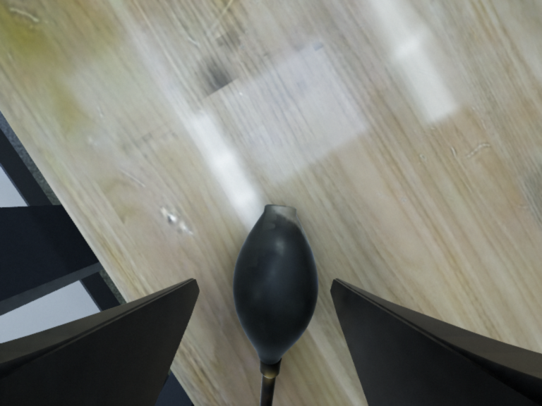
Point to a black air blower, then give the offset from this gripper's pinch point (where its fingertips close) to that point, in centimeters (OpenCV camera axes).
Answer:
(277, 281), offset (0.7, -0.6, -1.2)

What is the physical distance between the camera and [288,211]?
0.11 meters

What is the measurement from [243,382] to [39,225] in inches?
17.25

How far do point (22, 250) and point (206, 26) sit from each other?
424 millimetres

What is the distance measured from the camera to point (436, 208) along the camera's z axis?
0.14 metres

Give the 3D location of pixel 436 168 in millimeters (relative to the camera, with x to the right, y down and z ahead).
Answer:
(128, -27, 144)

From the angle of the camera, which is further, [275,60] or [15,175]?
[15,175]

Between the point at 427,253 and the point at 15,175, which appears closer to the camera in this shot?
the point at 427,253

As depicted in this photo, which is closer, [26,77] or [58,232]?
[26,77]

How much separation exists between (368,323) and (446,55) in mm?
198

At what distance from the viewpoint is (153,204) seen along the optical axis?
139 mm

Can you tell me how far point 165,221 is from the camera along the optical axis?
0.14 metres

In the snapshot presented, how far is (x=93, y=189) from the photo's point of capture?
0.450 feet

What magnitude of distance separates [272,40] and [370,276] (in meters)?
0.19

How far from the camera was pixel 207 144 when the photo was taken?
138 mm

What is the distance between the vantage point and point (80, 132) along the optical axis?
13.5 cm

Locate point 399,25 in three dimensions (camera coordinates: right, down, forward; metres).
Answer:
(0.096, -0.133, 0.138)

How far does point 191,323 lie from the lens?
0.471 feet
